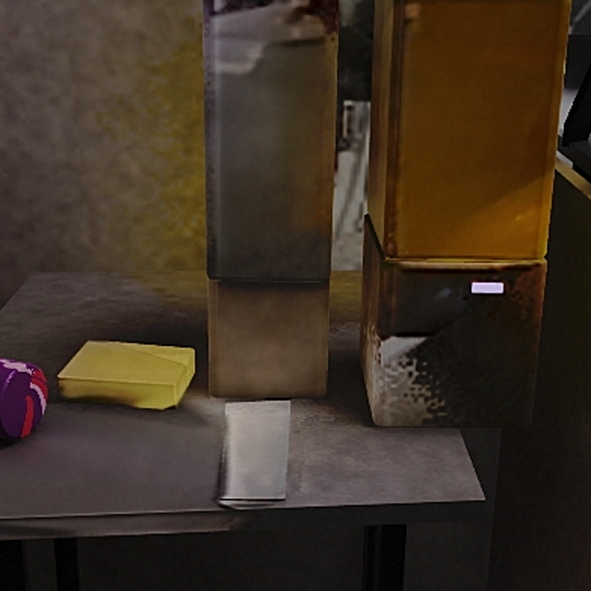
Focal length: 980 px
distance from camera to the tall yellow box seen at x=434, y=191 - 78.8 centimetres.
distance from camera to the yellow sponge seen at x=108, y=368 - 90.9 centimetres.
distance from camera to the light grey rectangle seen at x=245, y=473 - 76.5 centimetres.
